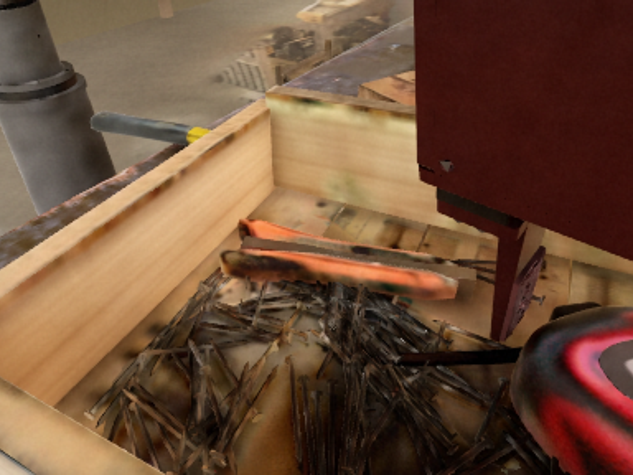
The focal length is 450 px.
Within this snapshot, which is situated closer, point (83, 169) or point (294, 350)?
point (294, 350)

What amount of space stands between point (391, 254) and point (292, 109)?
4.43 inches

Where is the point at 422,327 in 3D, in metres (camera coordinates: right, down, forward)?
(0.053, 0.045, 0.227)

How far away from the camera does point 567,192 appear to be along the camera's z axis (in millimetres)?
111

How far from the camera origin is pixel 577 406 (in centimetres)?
15.6

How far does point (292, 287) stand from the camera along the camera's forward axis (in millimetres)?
253

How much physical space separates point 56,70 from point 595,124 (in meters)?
0.836

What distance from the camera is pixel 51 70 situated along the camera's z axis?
2.337 ft

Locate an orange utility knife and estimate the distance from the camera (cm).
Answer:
(287, 251), 25.4 cm

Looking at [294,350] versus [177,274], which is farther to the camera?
[177,274]

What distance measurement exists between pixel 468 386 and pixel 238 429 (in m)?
0.100

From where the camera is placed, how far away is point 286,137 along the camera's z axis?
300 mm

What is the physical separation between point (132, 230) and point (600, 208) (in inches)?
7.09

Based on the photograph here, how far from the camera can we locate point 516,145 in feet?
0.366

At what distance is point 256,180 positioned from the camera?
304mm

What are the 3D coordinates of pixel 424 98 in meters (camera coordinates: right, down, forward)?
(0.028, -0.037, 0.120)

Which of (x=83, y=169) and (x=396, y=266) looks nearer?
(x=396, y=266)

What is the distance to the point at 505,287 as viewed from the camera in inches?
6.65
